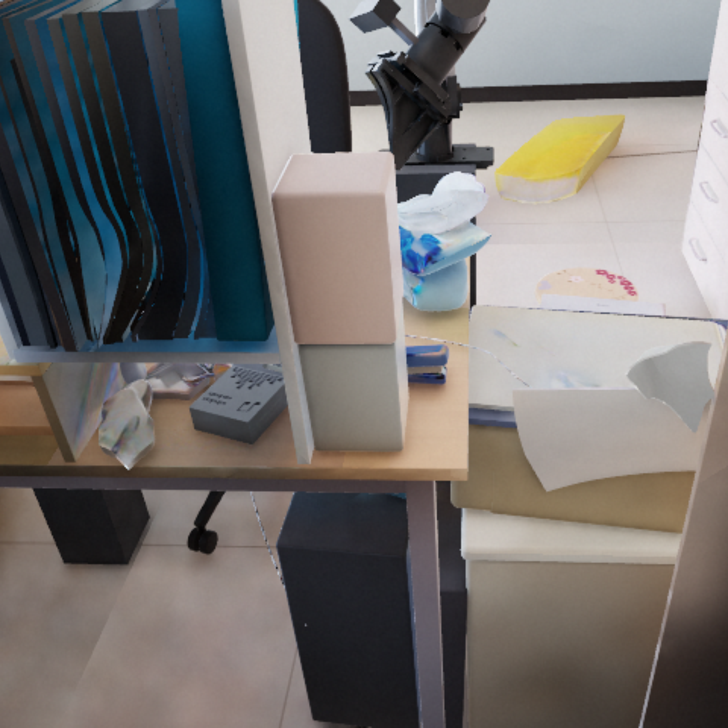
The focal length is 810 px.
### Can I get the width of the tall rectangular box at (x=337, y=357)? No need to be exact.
Probably around 4 inches.

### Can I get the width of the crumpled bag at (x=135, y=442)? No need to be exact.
Probably around 2 inches.

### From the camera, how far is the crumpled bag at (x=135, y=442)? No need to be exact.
It's about 33 inches away.

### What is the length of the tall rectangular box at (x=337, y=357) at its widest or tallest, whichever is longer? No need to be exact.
Estimated 12 inches.

